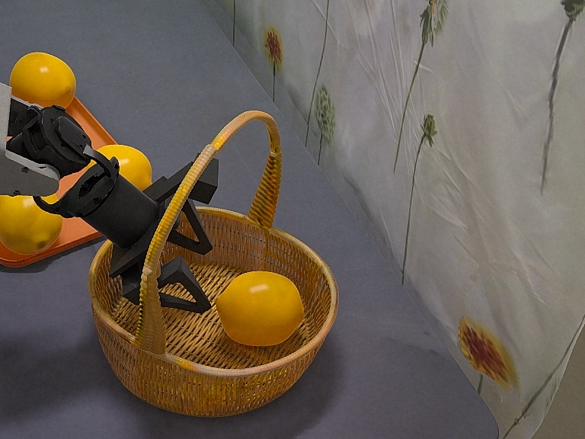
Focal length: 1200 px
lens-to-pixel [247, 334] distance (metres): 1.23
line length the wicker basket at [153, 345] to the yellow citrus fruit at [273, 300] (metres): 0.14
true distance pixel [67, 244] to pixel [577, 425] (metres): 1.18
3D dist pixel [20, 219] to pixel [232, 320] (metres): 0.27
pixel [20, 219] depth (metres): 1.31
